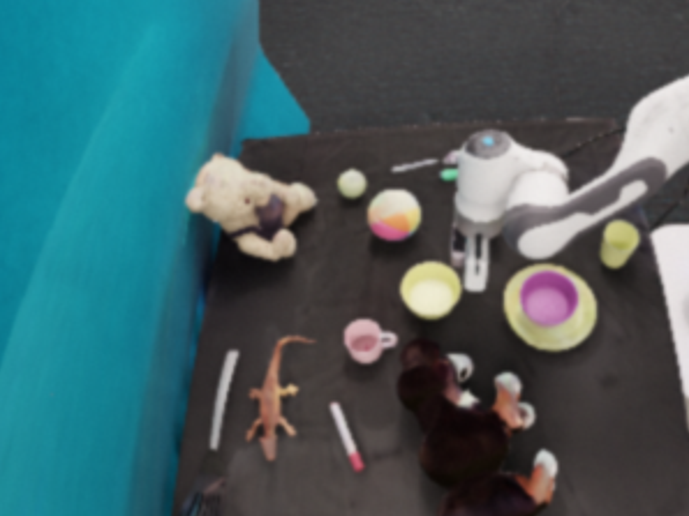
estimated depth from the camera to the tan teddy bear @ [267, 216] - 45.6 inches
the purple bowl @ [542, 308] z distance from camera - 41.6 inches
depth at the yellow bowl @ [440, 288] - 44.3 inches
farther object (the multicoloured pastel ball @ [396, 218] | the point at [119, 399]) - the multicoloured pastel ball @ [396, 218]
